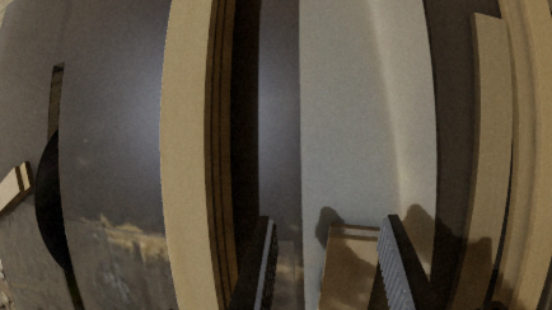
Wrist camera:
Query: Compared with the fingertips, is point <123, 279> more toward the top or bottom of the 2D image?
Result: bottom
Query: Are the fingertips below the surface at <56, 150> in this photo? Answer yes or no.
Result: yes
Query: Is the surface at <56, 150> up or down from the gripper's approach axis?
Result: down
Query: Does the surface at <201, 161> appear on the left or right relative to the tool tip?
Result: left
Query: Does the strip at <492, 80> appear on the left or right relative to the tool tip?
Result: right
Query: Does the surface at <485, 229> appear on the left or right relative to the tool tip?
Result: right
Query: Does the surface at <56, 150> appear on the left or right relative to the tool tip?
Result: left
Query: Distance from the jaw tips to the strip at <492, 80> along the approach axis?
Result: 0.089 m
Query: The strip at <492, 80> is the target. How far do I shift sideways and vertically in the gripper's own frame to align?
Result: 0.134 m right, 0.058 m up
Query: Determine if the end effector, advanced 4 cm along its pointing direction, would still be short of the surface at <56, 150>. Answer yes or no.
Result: yes
